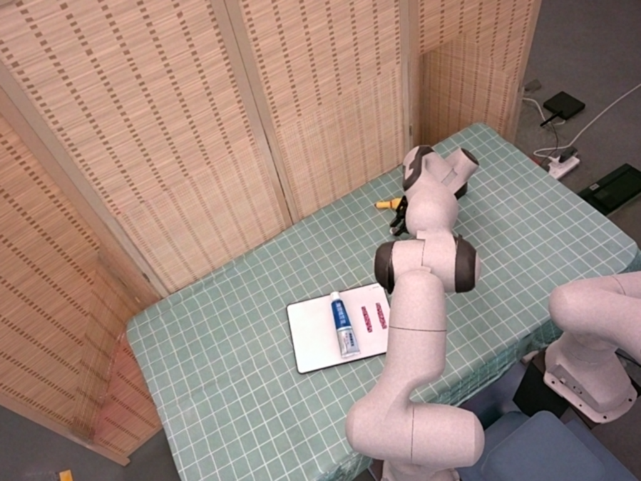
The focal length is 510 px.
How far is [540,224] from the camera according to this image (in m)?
1.59

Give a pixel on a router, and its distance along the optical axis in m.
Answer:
(572, 107), 2.811 m

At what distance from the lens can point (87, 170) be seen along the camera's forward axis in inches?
48.00

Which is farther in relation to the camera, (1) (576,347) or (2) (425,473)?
(1) (576,347)

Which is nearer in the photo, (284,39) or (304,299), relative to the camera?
(284,39)

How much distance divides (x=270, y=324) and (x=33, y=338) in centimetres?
64.8

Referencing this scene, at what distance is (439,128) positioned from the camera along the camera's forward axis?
182.7 centimetres

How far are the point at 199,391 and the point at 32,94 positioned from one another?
0.85 meters

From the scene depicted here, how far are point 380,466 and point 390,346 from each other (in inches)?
17.78

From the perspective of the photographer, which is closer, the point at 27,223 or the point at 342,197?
the point at 27,223

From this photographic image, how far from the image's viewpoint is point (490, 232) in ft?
5.25

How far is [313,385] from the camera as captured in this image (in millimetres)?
1398

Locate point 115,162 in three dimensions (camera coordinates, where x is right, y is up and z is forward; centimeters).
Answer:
(-49.5, 18.8, 124.2)

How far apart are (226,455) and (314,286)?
534mm

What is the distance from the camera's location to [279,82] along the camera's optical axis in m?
1.33

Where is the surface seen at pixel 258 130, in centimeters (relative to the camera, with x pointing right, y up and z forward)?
(-16.8, 29.9, 139.7)

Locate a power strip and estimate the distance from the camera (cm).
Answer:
(569, 161), 260.9 cm

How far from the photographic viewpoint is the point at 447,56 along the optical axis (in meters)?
1.60

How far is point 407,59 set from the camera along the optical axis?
59.77 inches
